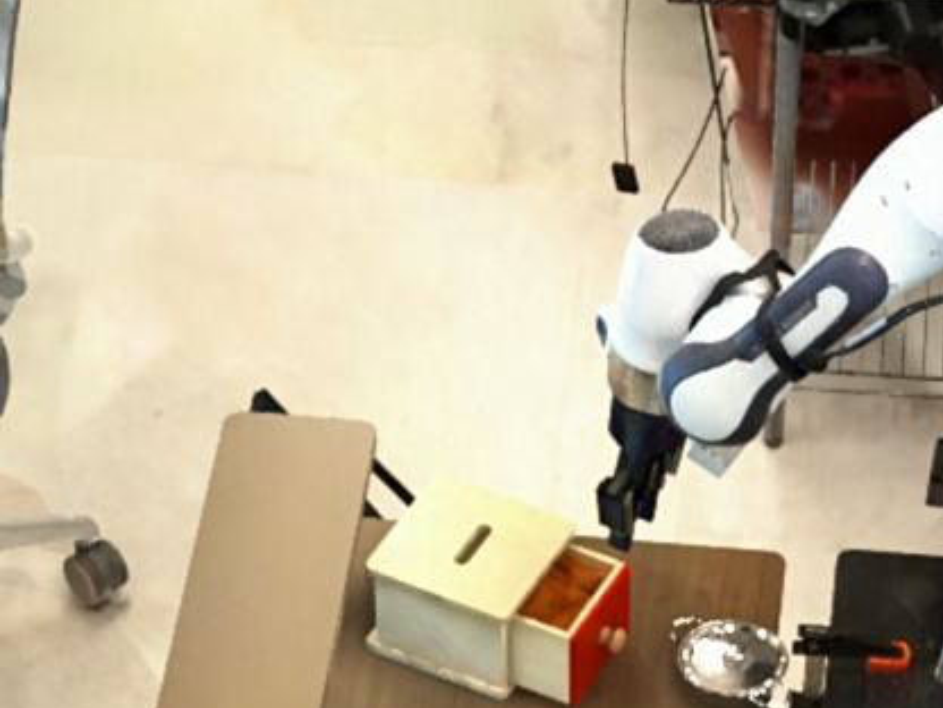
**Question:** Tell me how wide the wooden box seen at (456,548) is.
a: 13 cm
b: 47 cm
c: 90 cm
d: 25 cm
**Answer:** d

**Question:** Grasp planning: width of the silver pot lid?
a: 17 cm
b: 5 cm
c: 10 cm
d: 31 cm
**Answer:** c

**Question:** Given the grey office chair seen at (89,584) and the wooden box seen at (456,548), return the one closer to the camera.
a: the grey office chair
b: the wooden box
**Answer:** b

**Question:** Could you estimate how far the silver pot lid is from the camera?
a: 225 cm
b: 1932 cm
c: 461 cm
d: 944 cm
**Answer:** c

